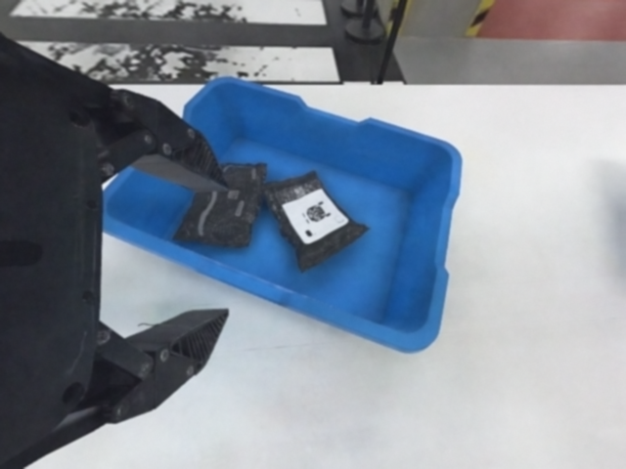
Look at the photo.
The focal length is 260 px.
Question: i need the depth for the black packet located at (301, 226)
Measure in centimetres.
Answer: About 29.0cm

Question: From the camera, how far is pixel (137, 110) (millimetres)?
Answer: About 100mm

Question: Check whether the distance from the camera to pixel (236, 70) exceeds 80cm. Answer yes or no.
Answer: Yes

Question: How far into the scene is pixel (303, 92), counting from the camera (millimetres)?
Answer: About 450mm

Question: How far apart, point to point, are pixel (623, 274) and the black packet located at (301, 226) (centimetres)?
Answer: About 40.5cm

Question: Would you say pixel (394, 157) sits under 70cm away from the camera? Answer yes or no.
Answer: Yes

